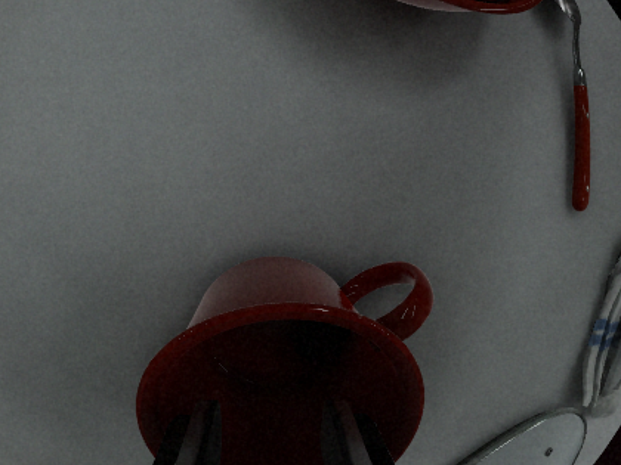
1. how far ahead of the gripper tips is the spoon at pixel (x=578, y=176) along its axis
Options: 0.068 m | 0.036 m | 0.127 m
0.068 m
